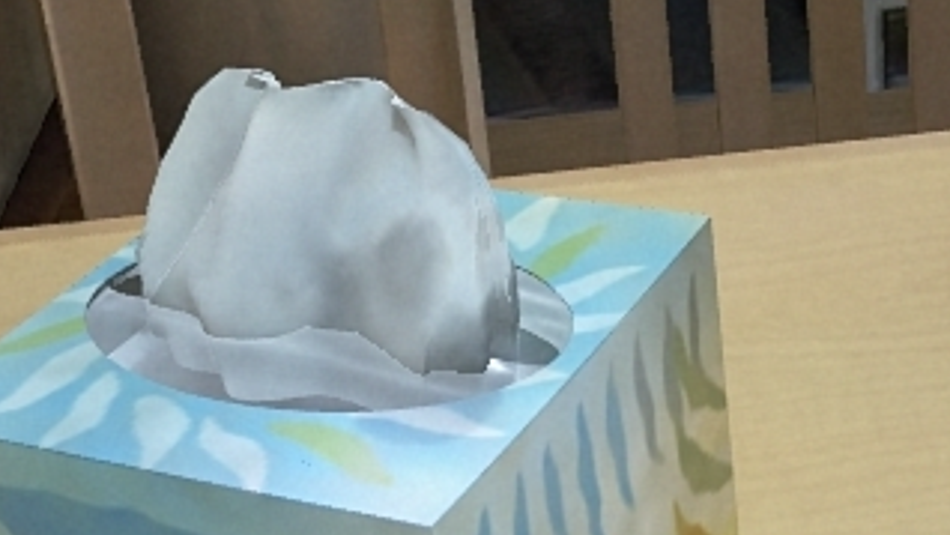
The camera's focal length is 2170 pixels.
gripper aperture needed for the white tissue at (365, 213)? Use a full sentence.
In reality, the white tissue at (365, 213) is 1.8 inches wide.
Depth reading at the white tissue at (365, 213)? Use a full sentence.
The white tissue at (365, 213) has a depth from the camera of 14.9 inches.
